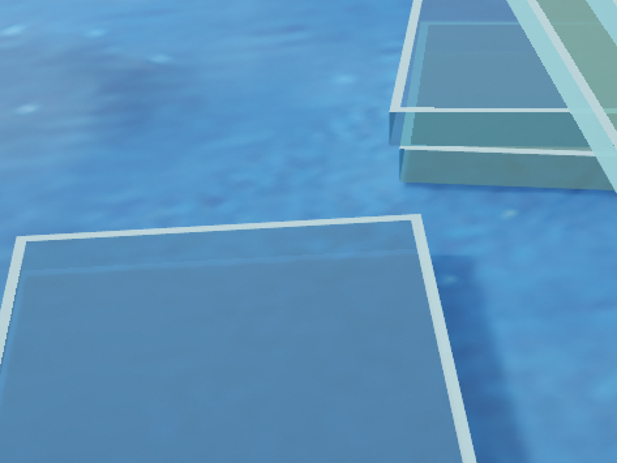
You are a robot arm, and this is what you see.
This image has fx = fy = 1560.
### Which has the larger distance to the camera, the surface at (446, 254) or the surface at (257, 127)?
the surface at (257, 127)

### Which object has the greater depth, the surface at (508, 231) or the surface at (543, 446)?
the surface at (508, 231)

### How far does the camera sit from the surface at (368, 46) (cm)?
24.7 cm

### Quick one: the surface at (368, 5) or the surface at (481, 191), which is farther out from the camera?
the surface at (368, 5)

